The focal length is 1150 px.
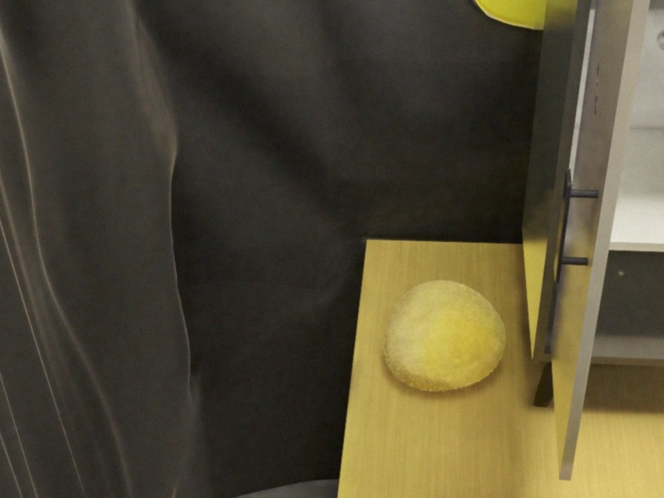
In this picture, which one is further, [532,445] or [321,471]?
[321,471]

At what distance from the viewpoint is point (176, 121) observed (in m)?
1.831

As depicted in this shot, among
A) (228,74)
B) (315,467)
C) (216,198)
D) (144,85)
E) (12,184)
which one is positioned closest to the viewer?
(12,184)

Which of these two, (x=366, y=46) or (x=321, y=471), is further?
(x=321, y=471)

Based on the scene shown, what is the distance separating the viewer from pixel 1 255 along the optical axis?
4.099 ft

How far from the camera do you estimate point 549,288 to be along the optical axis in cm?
154.4

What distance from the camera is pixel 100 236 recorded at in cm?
161.9

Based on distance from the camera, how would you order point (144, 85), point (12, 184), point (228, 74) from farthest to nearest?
point (228, 74)
point (144, 85)
point (12, 184)

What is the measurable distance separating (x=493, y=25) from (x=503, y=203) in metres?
0.361

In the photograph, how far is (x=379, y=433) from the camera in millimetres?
1679

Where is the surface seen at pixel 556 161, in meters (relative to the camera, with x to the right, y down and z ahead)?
(0.276, -0.108, 1.419)

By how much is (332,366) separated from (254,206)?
0.482 m

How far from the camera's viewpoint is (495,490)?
5.228 ft

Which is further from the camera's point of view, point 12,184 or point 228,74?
point 228,74

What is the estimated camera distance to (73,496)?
1492 mm

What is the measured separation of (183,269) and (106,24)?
2.064 feet

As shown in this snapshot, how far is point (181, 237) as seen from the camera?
2027mm

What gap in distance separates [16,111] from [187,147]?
57.0 cm

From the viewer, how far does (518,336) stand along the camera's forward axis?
1.829 metres

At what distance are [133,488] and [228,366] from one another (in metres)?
0.547

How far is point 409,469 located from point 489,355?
210 millimetres

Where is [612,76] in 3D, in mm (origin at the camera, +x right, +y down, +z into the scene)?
(276, -170, 1139)

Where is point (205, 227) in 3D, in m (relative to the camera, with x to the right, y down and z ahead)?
(-0.221, -0.038, 2.017)
